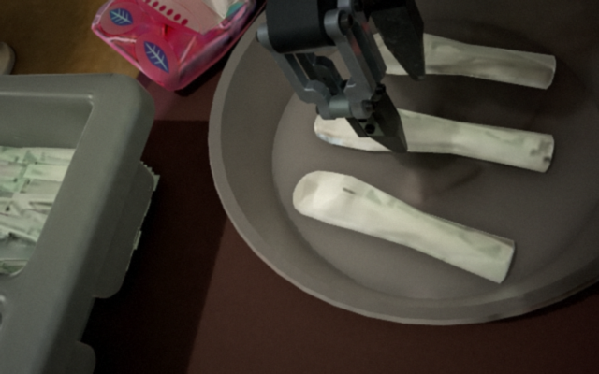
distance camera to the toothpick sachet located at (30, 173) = 14 inches
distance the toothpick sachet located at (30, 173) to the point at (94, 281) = 6 inches
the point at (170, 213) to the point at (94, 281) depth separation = 4 inches
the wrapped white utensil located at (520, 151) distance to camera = 11 inches
